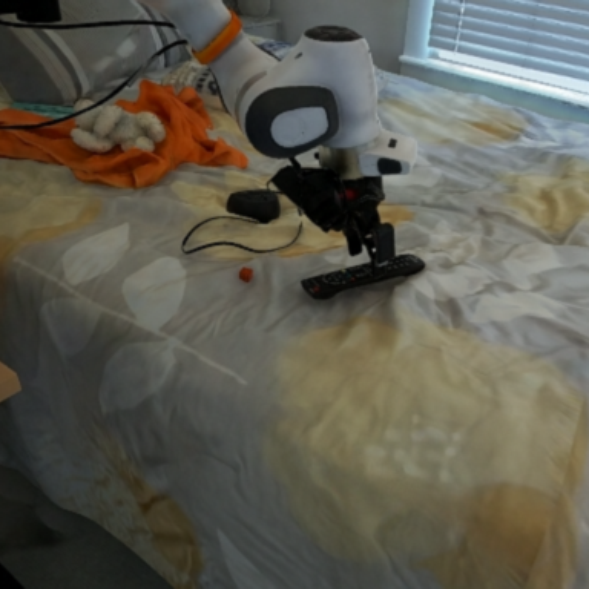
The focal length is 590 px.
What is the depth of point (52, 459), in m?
1.05
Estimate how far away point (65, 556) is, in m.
1.22
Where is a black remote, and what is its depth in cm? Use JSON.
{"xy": [342, 278], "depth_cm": 90.5}
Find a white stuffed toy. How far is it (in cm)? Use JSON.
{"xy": [102, 137], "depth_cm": 118.4}
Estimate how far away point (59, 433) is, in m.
1.03
